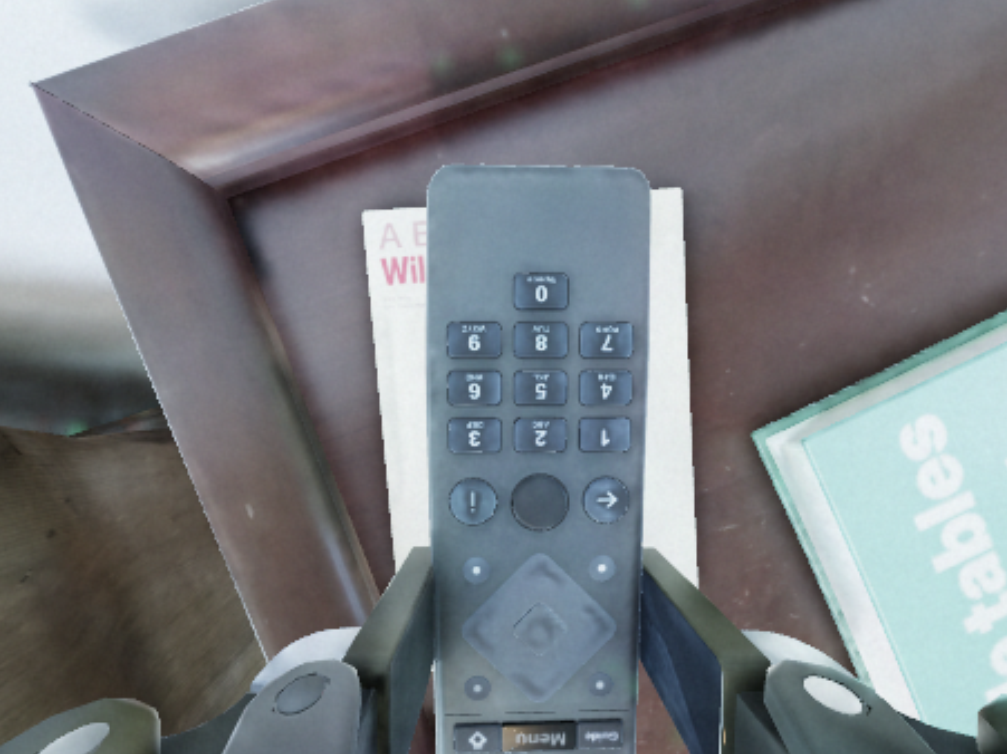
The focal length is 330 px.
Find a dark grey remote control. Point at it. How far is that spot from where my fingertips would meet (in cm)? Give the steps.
Where the fingertips would meet: at (532, 581), depth ≈ 8.4 cm
Dark grey remote control: at (510, 654), depth ≈ 6.9 cm
Forward = object depth - fingertip depth = 6.9 - 8.4 = -1.5 cm
Right of the fingertips ≈ -0.6 cm
Down from the fingertips ≈ 0.8 cm
Distance = sqrt(forward^2 + right^2 + down^2) = sqrt((-1.5)^2 + (-0.6)^2 + 0.8^2) = 1.8 cm
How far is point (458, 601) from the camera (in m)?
0.068
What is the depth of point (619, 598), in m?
0.069
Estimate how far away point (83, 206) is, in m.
0.105
